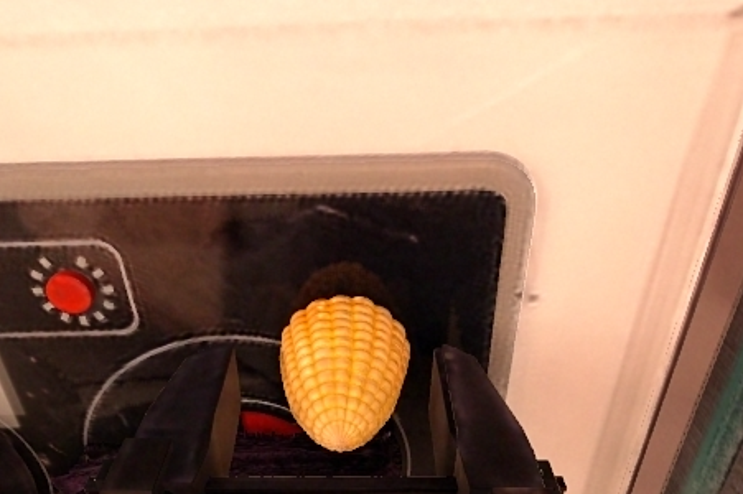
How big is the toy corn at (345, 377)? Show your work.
Physical size ≈ 4.1 cm
Edges: (345, 296), (345, 451)
Size in pixels = 451 - 296 = 155 px
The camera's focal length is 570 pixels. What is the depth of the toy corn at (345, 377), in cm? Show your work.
Depth = focal length × physical size / size in pixels = 570 × 4.1 / 155 = 15.1 cm
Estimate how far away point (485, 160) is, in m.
0.139
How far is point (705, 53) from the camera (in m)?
0.130
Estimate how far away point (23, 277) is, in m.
0.155
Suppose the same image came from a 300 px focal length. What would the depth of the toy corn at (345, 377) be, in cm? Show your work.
Depth = focal length × physical size / size in pixels = 300 × 4.1 / 155 = 7.9 cm
